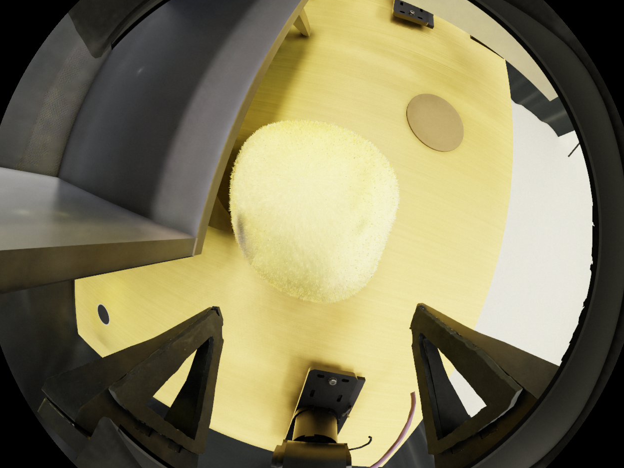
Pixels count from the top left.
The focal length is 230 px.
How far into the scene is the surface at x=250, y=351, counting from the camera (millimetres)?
roughly 303mm

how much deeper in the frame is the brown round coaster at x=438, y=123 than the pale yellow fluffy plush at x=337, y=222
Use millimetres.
roughly 105mm

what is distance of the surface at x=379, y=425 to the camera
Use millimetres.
roughly 294mm

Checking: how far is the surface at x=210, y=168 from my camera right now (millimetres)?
roughly 165mm

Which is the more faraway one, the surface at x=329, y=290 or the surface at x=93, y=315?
the surface at x=93, y=315

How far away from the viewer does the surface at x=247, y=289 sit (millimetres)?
roughly 302mm

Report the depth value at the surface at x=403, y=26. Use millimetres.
roughly 283mm

